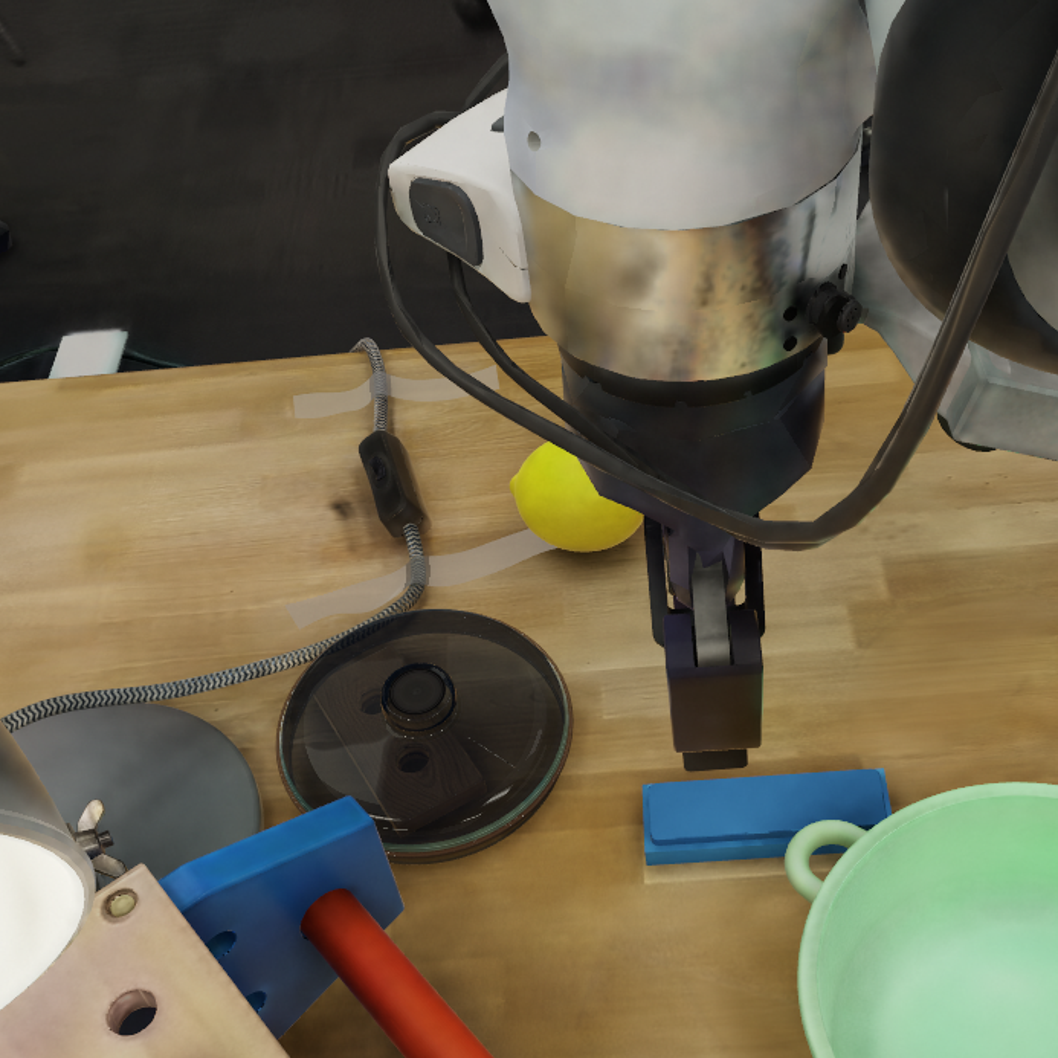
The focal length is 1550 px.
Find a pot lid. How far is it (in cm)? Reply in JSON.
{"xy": [480, 727], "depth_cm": 61.9}
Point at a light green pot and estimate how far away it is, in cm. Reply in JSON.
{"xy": [942, 941], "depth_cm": 56.2}
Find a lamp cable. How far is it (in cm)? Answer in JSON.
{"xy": [72, 703], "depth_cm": 60.3}
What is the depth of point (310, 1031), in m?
0.563
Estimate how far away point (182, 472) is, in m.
0.780
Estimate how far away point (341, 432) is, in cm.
79.1
